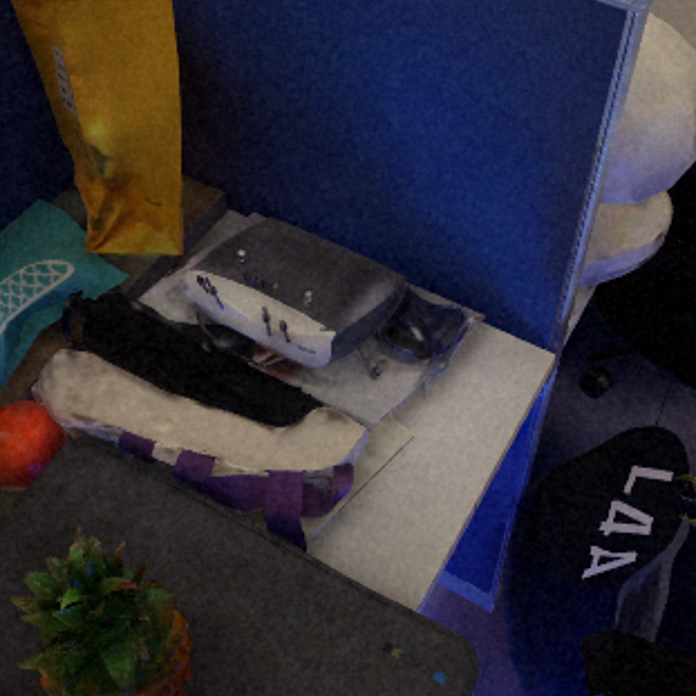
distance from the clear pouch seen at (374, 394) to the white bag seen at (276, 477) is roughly 5.3 in
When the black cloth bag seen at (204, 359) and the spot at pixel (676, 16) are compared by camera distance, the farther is the spot at pixel (676, 16).
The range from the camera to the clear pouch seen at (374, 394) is 36.0 in.
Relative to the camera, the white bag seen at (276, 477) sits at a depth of 33.3 in.
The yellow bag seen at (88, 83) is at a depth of 34.5 in.
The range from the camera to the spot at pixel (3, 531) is 32.4 in.
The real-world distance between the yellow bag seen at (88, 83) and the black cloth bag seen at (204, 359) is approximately 11.5 in.
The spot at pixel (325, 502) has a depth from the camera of 33.6 in.
